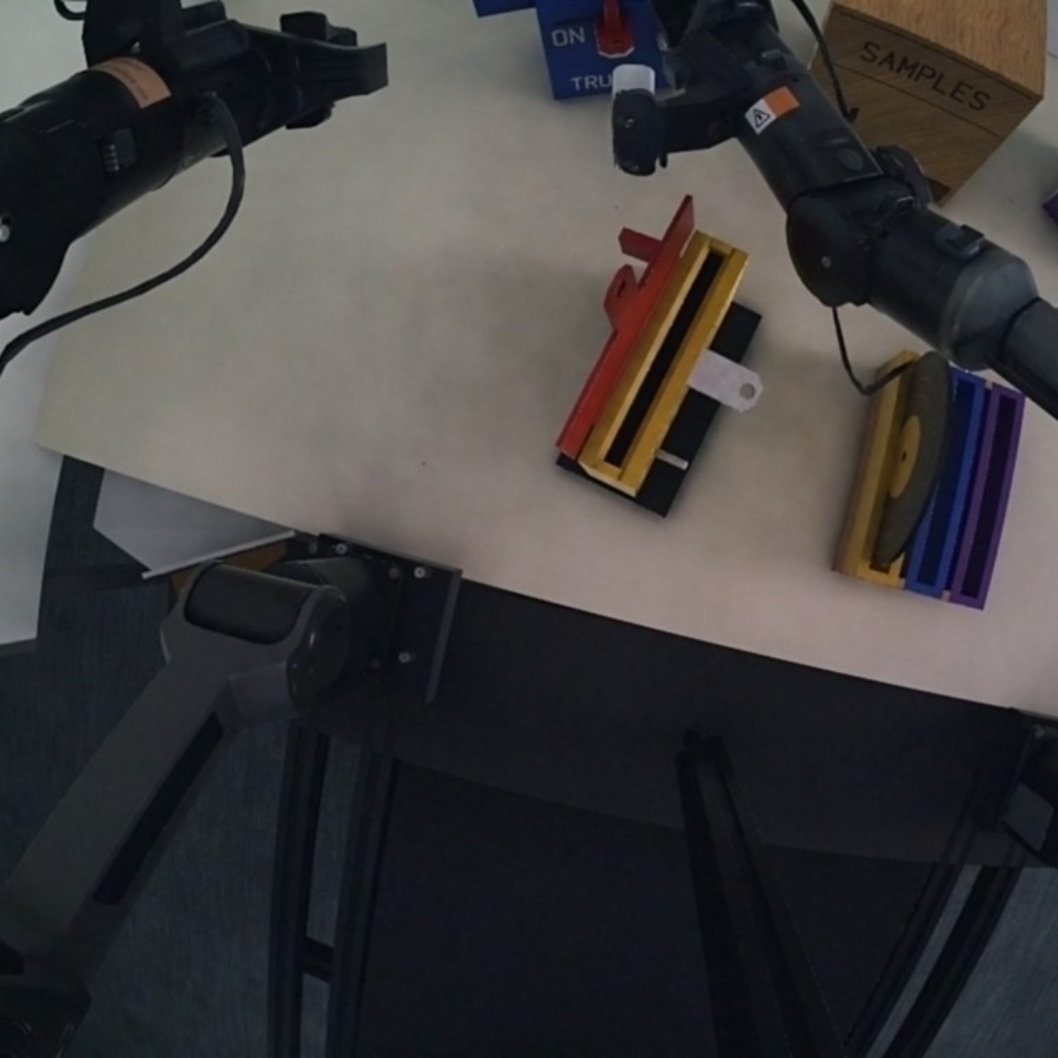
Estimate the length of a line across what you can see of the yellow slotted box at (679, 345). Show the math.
Physical span ≈ 18.5 cm
Edge pixels: (632, 502), (713, 236)
Span in the image = √((713 - 632)² + (502 - 236)²) = 278 px
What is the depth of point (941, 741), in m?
0.499
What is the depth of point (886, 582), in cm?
43.8
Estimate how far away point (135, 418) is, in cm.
52.3
